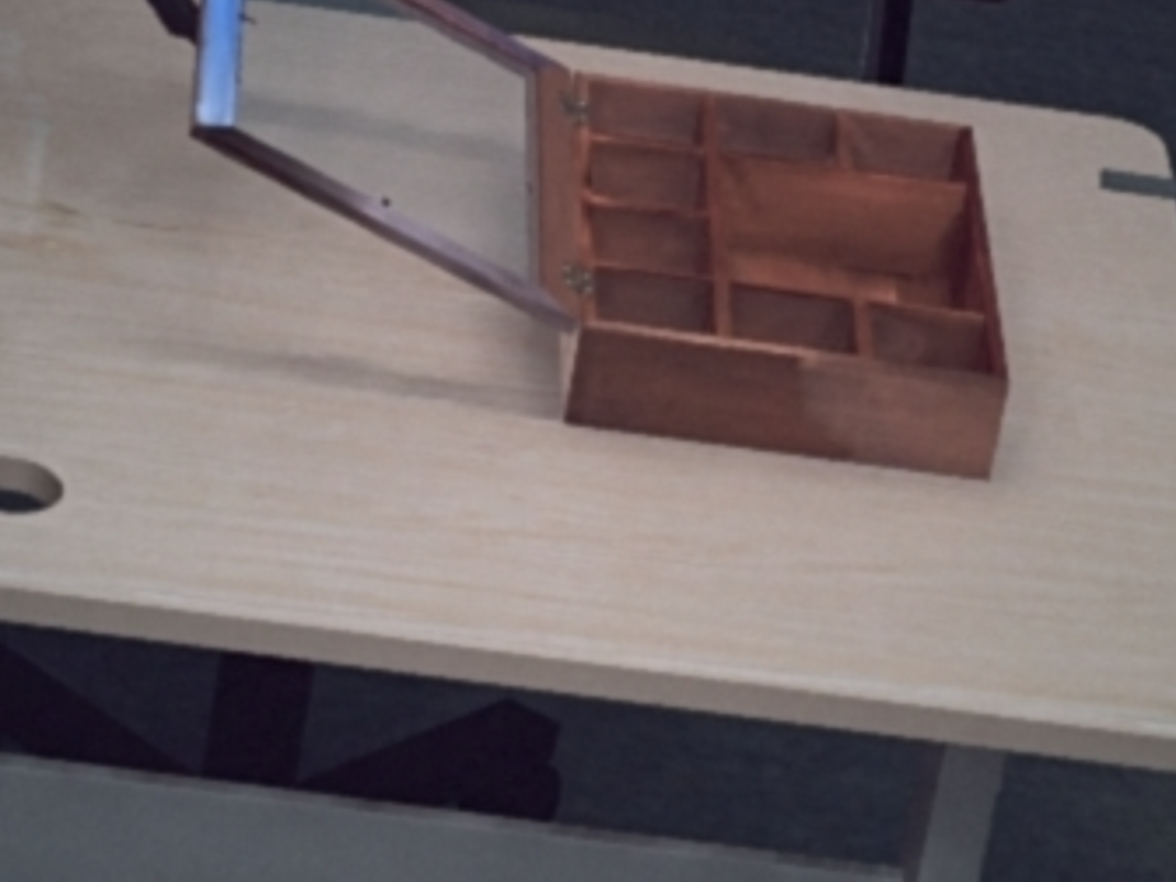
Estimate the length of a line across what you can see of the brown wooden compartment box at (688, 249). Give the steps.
True size ≈ 38.9 cm
Edge pixels: (192, 87), (1004, 353)
Apparent size = √((1004 − 192)² + (353 − 87)²) = 854 px
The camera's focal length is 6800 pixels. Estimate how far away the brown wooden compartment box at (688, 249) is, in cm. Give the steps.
Distance = focal length × true size / apparent size = 6800 × 38.9 / 854 = 309.7 cm
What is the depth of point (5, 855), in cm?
316.6
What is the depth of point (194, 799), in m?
3.155
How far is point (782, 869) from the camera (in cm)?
318.1
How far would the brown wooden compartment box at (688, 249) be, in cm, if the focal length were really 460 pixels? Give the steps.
Distance = focal length × true size / apparent size = 460 × 38.9 / 854 = 21.0 cm
